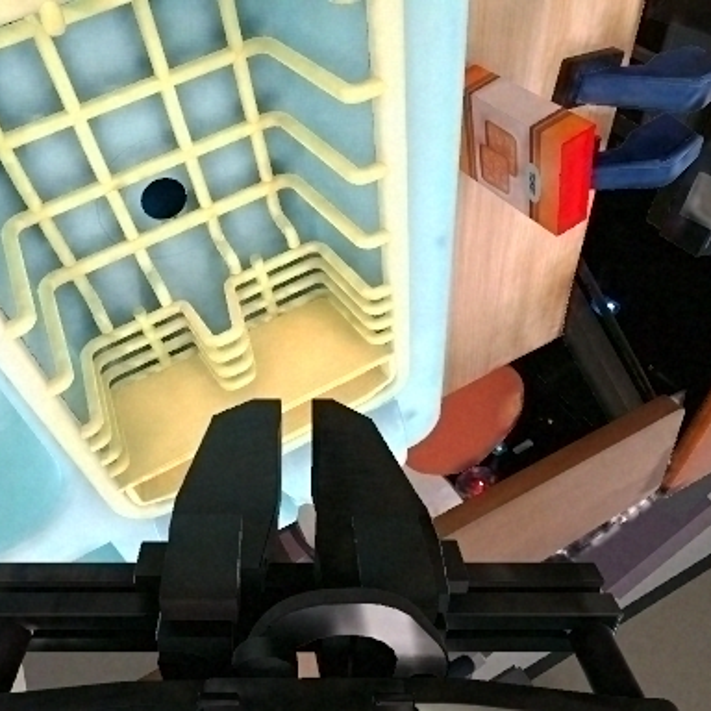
With the gripper as reference, the blue clamp at pixel [671, 82] sits to the right.
From the fingertips, the distance to the yellow dish rack at pixel [326, 339] comes to 11.4cm.
Along where the gripper points, the separation between its tips and the blue clamp at pixel [671, 82] is 20.0cm.
The spot at pixel [97, 417] lies roughly 8.5cm from the fingertips.
Seen from the wrist camera, the blue clamp at pixel [671, 82] sits off the gripper axis vertically, at 5.3cm up.
